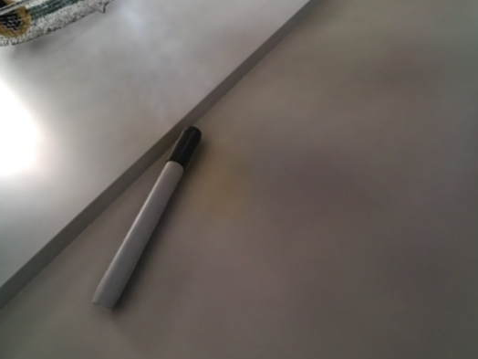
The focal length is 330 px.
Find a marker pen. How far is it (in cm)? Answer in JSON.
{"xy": [129, 244], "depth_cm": 19.8}
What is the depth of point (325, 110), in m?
0.249
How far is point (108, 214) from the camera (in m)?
0.241
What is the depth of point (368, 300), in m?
0.153
